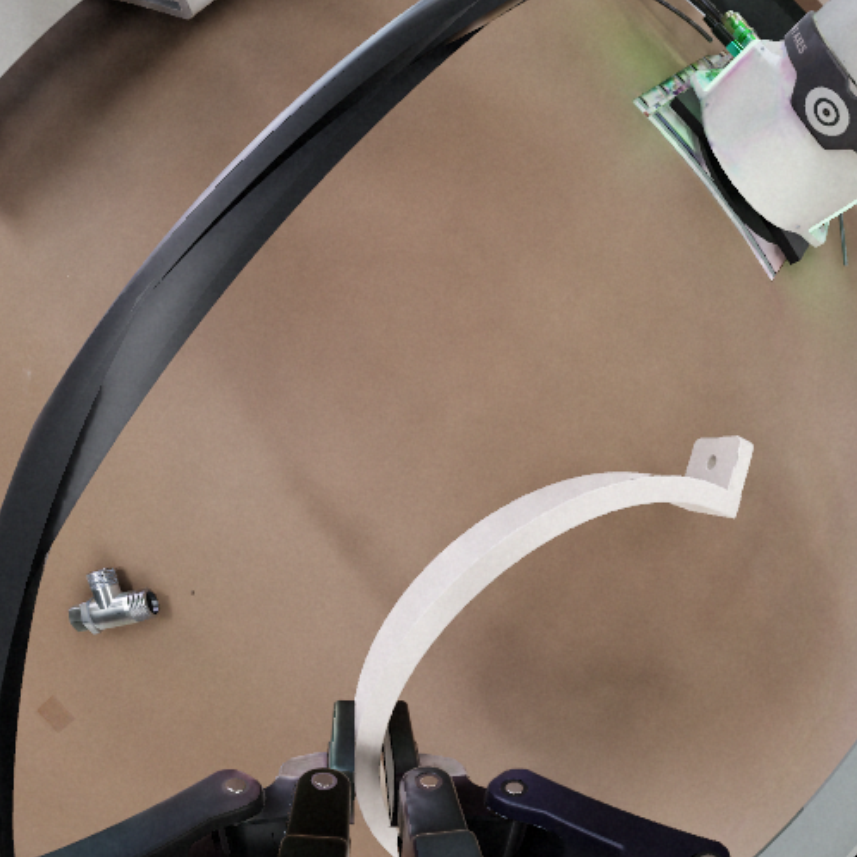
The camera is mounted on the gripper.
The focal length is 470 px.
Q1. Could you estimate how far the silver metal connector seen at (117, 610) is from the camera? Give it in cm.
A1. 22.3 centimetres.

Q2. gripper has to go right for the silver metal connector seen at (117, 610)?
A2. No.

